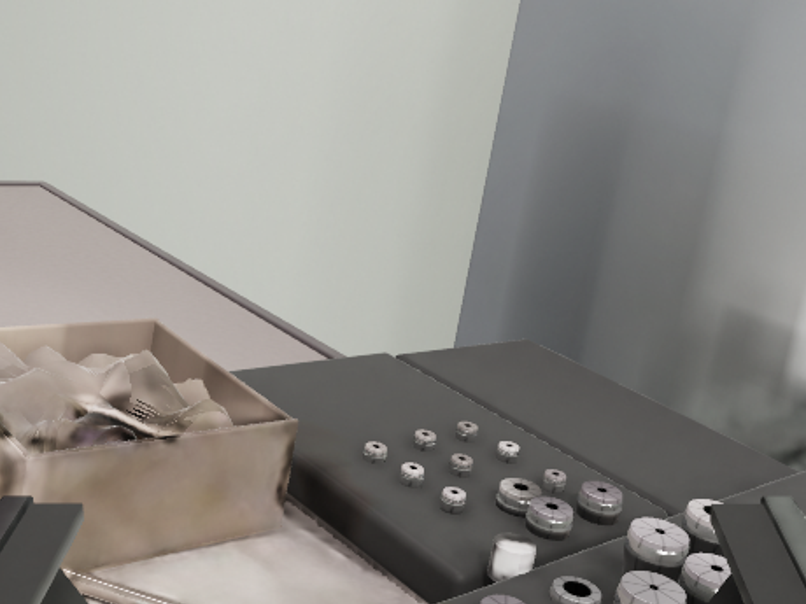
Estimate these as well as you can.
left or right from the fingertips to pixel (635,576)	right
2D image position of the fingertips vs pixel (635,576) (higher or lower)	higher
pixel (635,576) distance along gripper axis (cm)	29
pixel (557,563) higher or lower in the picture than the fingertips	lower
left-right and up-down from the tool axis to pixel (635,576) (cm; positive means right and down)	[9, 20]
